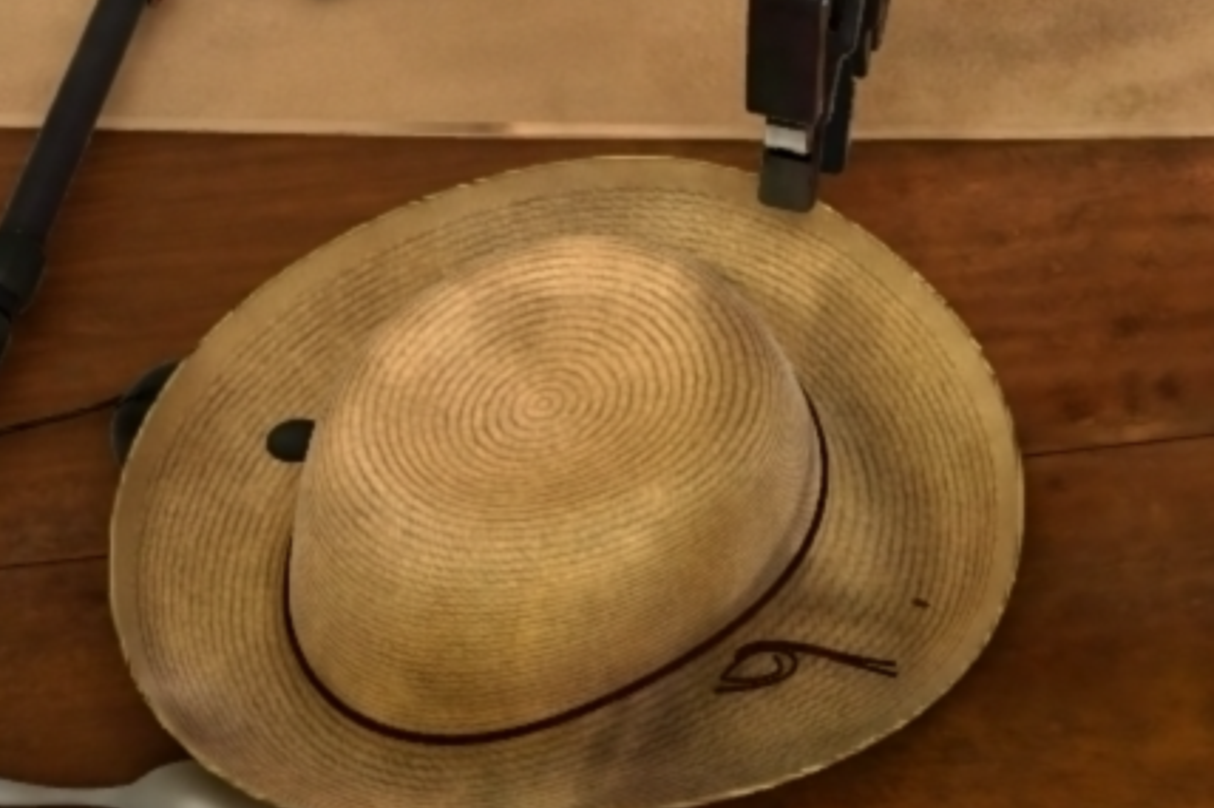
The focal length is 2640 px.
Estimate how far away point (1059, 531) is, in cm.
101.0
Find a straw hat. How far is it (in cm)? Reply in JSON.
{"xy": [571, 480], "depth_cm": 89.0}
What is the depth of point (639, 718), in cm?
93.5
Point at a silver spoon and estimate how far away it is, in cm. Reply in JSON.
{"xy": [160, 806], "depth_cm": 90.8}
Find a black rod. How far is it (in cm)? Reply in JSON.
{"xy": [18, 245], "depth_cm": 106.8}
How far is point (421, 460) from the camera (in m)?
0.899
